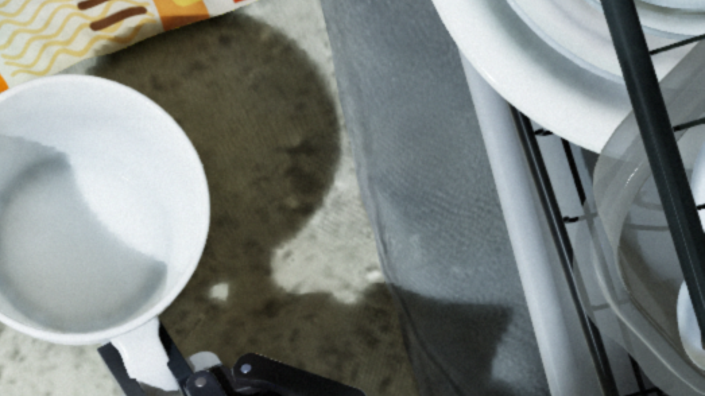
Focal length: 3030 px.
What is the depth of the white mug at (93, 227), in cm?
119.8
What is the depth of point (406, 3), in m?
1.299
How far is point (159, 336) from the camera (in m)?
1.210
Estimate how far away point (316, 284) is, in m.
1.292
